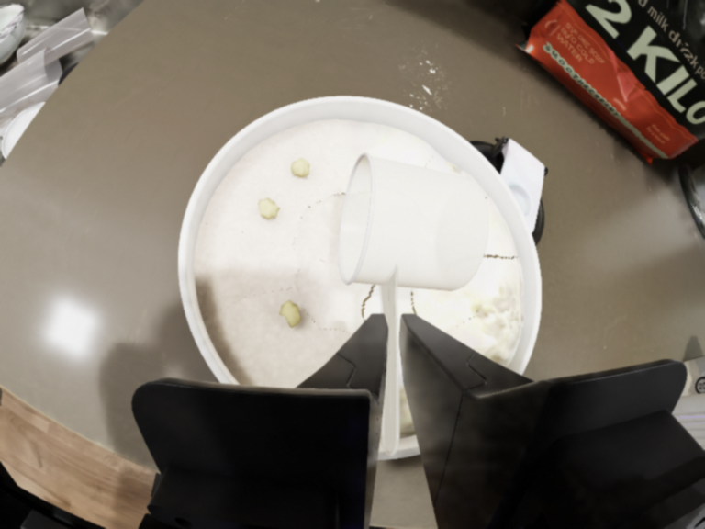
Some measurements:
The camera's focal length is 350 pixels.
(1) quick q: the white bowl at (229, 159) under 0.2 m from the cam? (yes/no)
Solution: Yes
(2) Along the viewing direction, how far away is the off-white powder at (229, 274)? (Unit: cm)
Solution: 13.5 cm
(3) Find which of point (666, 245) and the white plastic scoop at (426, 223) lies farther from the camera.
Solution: Point (666, 245)
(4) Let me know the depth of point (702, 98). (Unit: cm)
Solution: 23.2 cm
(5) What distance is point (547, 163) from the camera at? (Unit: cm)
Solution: 29.6 cm
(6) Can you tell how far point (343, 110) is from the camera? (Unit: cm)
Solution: 16.6 cm
